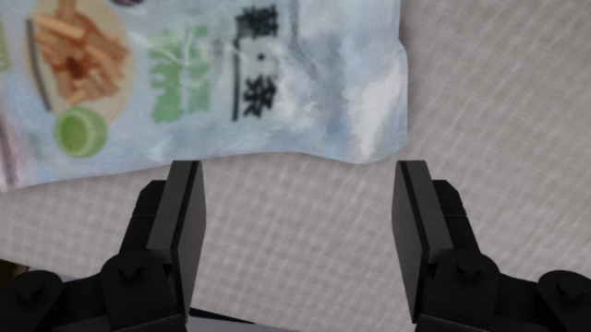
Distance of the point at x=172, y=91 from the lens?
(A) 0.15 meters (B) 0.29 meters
B
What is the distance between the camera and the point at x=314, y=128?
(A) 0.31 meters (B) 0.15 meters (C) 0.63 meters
A
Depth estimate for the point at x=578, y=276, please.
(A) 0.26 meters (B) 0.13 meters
B
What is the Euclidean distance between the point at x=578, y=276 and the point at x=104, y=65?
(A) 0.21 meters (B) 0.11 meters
A
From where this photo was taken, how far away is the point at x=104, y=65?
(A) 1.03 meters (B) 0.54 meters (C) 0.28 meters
C
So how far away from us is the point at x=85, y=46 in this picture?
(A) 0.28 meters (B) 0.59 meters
A
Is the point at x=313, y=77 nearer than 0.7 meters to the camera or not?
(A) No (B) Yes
B
